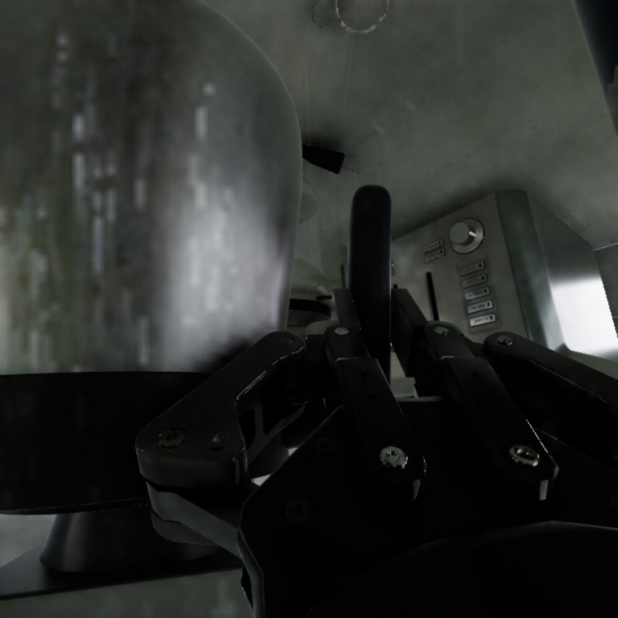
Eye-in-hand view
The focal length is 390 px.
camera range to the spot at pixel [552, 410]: 111 millimetres
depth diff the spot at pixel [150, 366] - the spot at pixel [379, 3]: -113 millimetres
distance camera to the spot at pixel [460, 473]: 79 millimetres
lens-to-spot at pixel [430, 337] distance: 124 millimetres
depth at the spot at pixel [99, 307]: 110 millimetres
